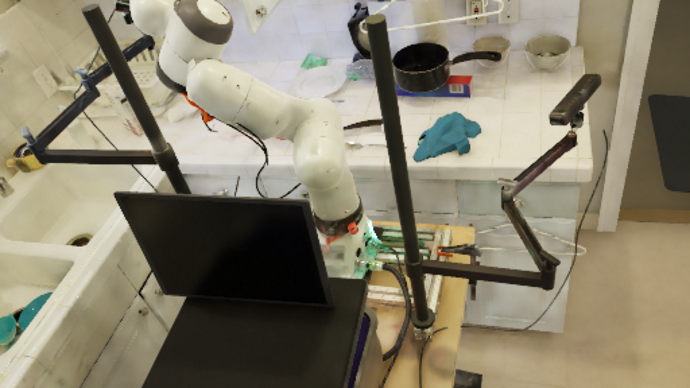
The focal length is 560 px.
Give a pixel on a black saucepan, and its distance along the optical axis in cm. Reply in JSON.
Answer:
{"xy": [419, 66], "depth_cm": 191.6}

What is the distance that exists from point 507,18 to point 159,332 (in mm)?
1592

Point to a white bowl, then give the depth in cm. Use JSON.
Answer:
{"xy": [553, 54], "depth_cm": 188.1}

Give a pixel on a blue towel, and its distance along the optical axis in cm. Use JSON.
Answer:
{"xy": [446, 135], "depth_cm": 162.9}

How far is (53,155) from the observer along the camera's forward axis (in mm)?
1154

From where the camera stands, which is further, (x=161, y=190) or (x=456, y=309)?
(x=161, y=190)

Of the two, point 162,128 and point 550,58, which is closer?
point 550,58

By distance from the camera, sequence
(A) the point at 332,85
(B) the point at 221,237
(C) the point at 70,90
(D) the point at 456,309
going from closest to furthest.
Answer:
(B) the point at 221,237
(D) the point at 456,309
(A) the point at 332,85
(C) the point at 70,90

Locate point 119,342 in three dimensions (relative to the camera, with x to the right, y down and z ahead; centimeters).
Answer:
(-68.9, 45.4, 169.4)

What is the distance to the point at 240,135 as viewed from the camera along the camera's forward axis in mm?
1928

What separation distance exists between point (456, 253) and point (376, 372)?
398 mm

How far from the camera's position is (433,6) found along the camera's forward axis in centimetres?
178.8

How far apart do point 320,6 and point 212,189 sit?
779 mm

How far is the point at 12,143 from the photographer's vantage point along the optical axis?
2.014 meters

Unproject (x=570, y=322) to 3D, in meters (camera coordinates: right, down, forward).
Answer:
(0.882, 0.503, 2.170)

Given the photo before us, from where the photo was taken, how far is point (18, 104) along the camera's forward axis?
2.030m

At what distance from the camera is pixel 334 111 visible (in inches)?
48.65

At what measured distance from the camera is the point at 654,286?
2213 millimetres

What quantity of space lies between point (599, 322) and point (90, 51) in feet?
7.685

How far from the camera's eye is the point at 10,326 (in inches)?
68.57
